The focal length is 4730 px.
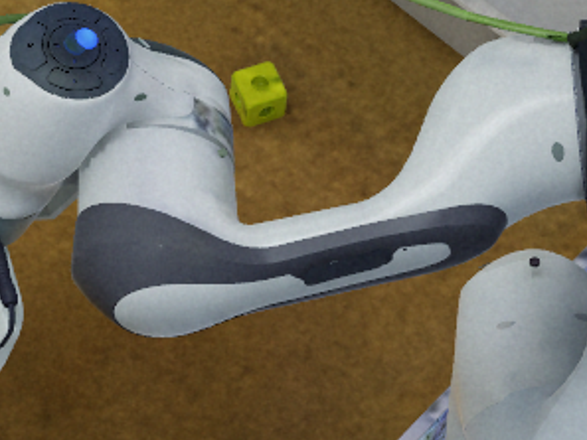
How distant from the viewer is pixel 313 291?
2.886 m

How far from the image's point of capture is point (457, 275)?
348.5 centimetres

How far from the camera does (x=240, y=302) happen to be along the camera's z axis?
9.419 ft

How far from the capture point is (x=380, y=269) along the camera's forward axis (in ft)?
9.455

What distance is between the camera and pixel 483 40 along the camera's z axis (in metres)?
3.536

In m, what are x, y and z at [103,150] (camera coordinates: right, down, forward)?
(-0.116, -0.042, 2.887)

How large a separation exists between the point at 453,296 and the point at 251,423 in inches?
7.27

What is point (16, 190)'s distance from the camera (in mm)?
2903

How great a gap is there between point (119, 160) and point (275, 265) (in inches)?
4.59

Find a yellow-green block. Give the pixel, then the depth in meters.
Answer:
[253,97], 3.513 meters

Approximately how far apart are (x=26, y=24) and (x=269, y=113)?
0.701 metres

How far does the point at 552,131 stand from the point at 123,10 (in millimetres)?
772

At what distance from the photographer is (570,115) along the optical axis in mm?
2874

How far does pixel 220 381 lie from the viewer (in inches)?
134.86

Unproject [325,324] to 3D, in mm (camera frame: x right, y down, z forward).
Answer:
(23, 76, 3456)
